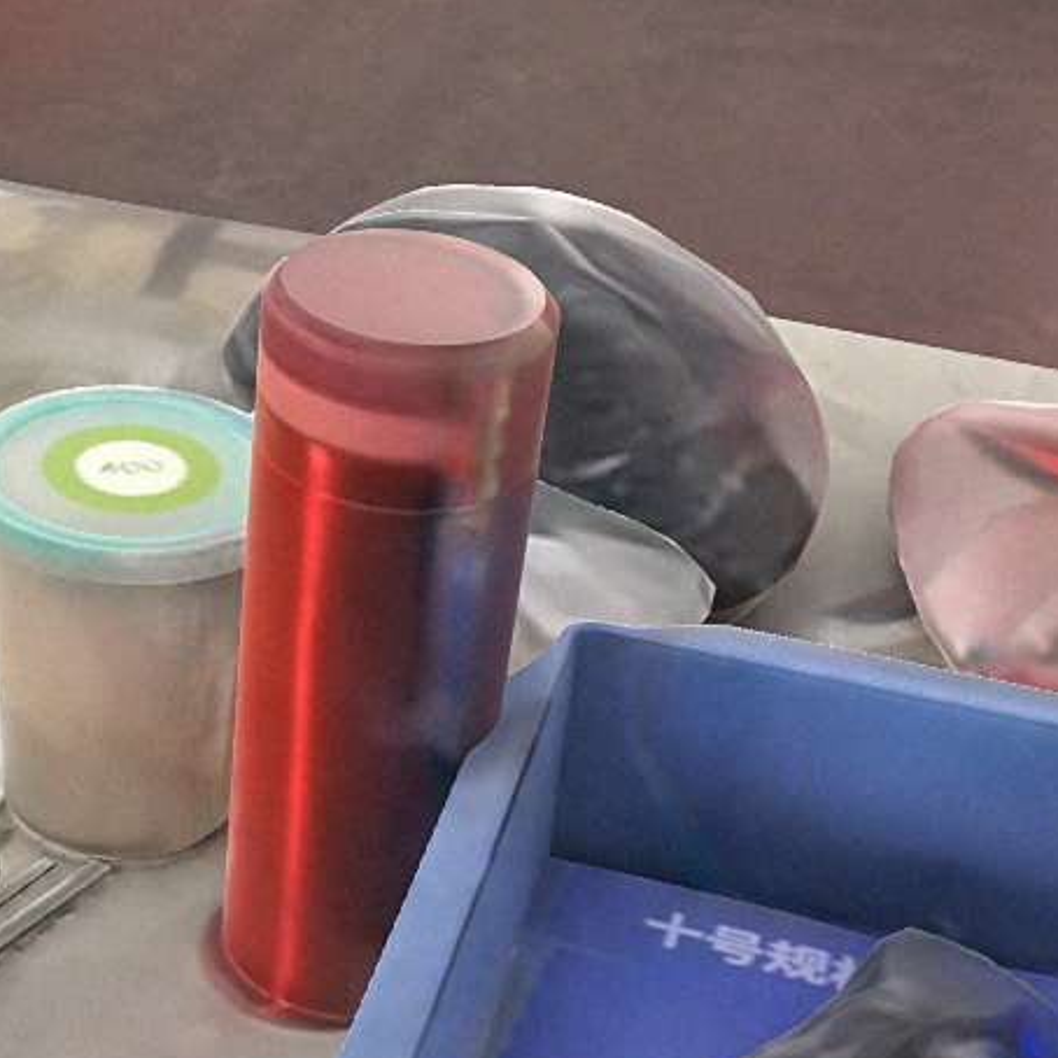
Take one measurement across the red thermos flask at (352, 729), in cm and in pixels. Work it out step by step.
Actual span: about 5.8 cm
Edges: (235, 716), (477, 744)
Span in the image = sqrt((477 - 235)^2 + (744 - 716)^2) = 244 px
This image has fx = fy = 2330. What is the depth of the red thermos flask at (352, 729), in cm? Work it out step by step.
Distance = focal length * actual span / span in the image = 2330 * 5.8 / 244 = 55.4 cm
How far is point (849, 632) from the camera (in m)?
0.743
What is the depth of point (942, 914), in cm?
60.8
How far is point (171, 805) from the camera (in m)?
0.607
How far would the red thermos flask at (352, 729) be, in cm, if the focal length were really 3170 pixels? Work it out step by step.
Distance = focal length * actual span / span in the image = 3170 * 5.8 / 244 = 75.4 cm
